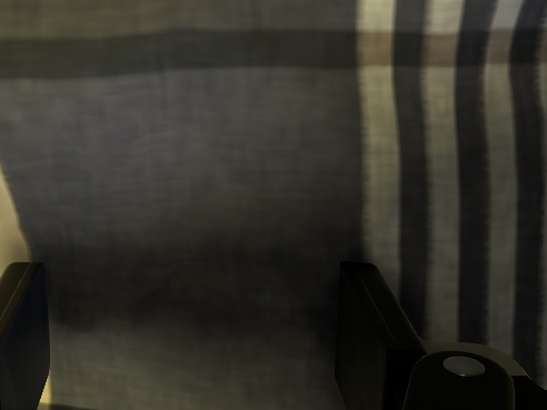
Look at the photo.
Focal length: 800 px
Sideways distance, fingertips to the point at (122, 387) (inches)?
Left: 0.5 inches.
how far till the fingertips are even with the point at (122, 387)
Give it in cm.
0.7 centimeters.
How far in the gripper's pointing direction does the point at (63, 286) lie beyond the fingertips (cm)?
0.7 centimeters.
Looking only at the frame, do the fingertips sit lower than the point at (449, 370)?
No.
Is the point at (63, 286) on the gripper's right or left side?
Left.
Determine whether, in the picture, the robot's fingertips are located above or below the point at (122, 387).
Above.
